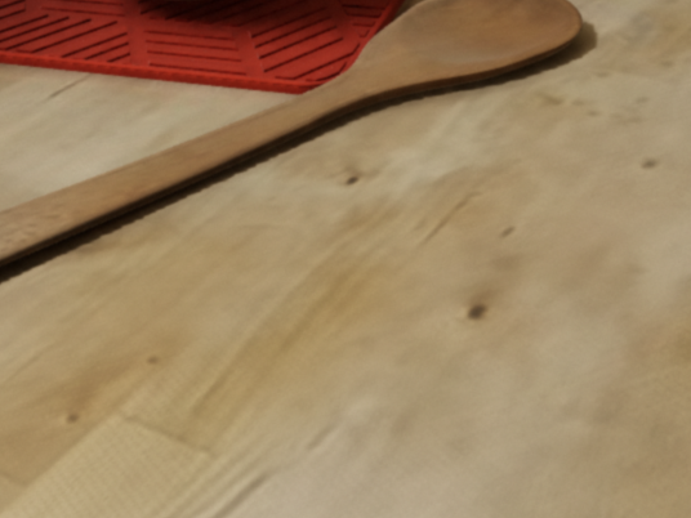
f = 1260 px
dist the wooden spoon at (517,18) to the point at (307,391), in inches? Roughly is fine.
Answer:
10
ok so the wooden spoon at (517,18) and the point at (348,177), which one is further away from the camera in this shot
Answer:
wooden spoon at (517,18)
What distance separates the point at (530,308) from the camera, in inches? Roughly is fine.
Answer:
14
What's the as-the-crow-flies distance from the point at (204,349) to the point at (348,177), in inches? Roughly is fine.
Answer:
4
What distance is the point at (646,126) from the camera at, in inches? Roughly is fine.
Answer:
18
Tell me the distance from the camera to the point at (507,425). (in inches) Roughly is fine.
Answer:
13
How far does the point at (204,349) lie from the point of view of this shot, in inches? Roughly is fine.
Answer:
14
Range to the point at (98,387), in inches? Roughly is fine.
Answer:
13
